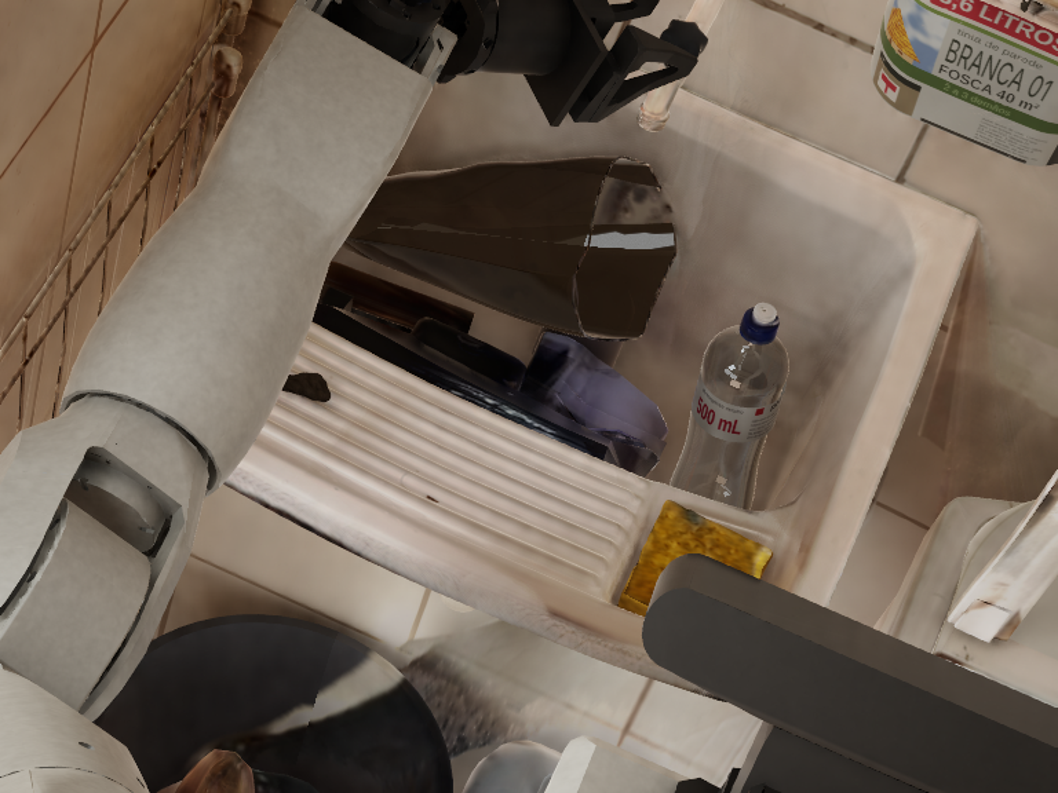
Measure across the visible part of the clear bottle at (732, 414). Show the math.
Physical span ≈ 6.0 cm
Edge pixels: (691, 403), (773, 426)
Apparent span = √((773 - 691)² + (426 - 403)²) = 85 px
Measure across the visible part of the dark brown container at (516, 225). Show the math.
Physical span ≈ 11.6 cm
Edge pixels: (489, 308), (538, 161)
Apparent span = √((538 - 489)² + (308 - 161)²) = 155 px
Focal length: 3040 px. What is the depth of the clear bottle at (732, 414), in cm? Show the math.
Distance = focal length · physical span / apparent span = 3040 · 6.0 / 85 = 214.6 cm
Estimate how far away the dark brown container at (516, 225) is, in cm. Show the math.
Distance = focal length · physical span / apparent span = 3040 · 11.6 / 155 = 227.5 cm
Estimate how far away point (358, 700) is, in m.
2.771
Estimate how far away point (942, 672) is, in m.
1.065
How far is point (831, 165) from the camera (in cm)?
213.3
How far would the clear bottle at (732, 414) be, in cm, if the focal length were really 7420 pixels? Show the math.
Distance = focal length · physical span / apparent span = 7420 · 6.0 / 85 = 523.8 cm
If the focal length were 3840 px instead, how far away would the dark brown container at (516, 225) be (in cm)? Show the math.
Distance = focal length · physical span / apparent span = 3840 · 11.6 / 155 = 287.4 cm
